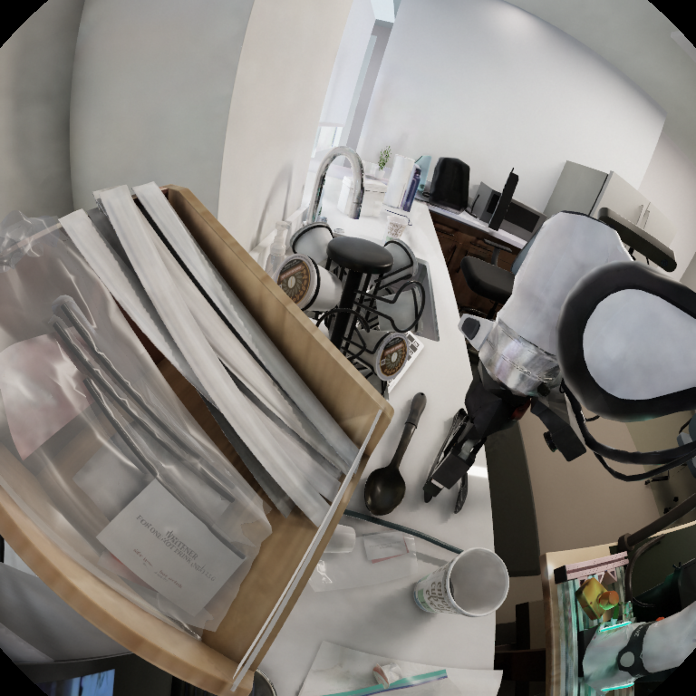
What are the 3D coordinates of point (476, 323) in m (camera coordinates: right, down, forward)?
(0.140, -0.027, 0.325)

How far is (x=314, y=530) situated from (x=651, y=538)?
117.4cm

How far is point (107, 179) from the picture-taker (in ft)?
1.494

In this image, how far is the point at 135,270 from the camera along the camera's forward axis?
11.7 cm

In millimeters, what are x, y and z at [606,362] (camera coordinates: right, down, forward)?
(142, 8, 133)

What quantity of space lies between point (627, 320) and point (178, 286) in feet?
0.760

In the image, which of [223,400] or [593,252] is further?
[593,252]

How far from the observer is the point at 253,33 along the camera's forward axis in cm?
30.3

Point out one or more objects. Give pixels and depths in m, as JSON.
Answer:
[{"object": "long thin white packet", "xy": [176, 234], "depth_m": 0.143}, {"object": "coffee pod carousel", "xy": [350, 253], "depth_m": 0.277}]

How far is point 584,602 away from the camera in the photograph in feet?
1.238

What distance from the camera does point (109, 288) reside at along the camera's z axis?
11.0 centimetres

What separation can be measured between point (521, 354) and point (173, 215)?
28.7 centimetres

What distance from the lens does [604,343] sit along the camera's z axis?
0.440 ft

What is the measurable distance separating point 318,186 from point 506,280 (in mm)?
1593

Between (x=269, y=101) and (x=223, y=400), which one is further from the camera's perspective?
(x=269, y=101)

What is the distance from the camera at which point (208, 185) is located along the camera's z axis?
1.504 ft

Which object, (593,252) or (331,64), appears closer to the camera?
(593,252)

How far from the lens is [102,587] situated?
6.8 cm
